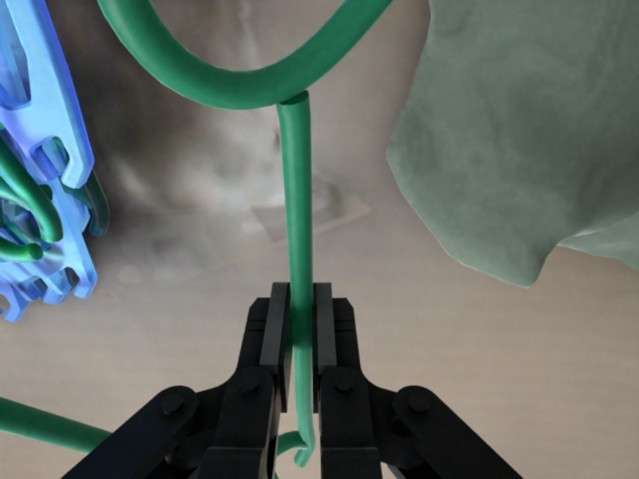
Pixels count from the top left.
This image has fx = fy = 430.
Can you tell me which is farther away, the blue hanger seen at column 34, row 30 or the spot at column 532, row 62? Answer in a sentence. The farther one is the spot at column 532, row 62.
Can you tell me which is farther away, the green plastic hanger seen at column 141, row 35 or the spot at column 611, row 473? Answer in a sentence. The farther one is the spot at column 611, row 473.
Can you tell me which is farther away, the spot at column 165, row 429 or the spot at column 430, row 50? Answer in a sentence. The farther one is the spot at column 430, row 50.
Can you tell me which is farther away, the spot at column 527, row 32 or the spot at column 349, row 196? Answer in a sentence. The farther one is the spot at column 349, row 196.
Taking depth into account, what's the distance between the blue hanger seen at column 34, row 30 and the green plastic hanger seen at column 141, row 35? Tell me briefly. Close to 96 millimetres.
